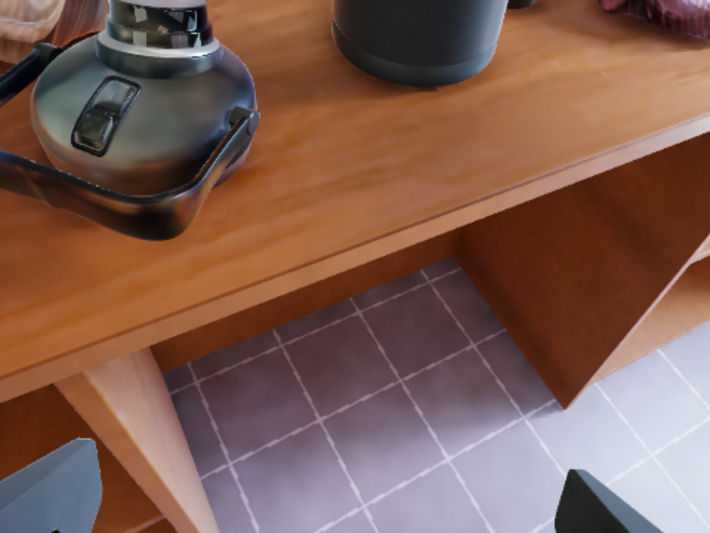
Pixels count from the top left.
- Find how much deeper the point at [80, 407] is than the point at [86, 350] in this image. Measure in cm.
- Looks like 11.2 centimeters.
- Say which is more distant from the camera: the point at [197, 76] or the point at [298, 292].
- That would be the point at [298, 292].
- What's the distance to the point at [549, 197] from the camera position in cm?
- I'd estimate 115.7 centimeters.
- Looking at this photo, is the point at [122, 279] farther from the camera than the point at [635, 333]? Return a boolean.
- False
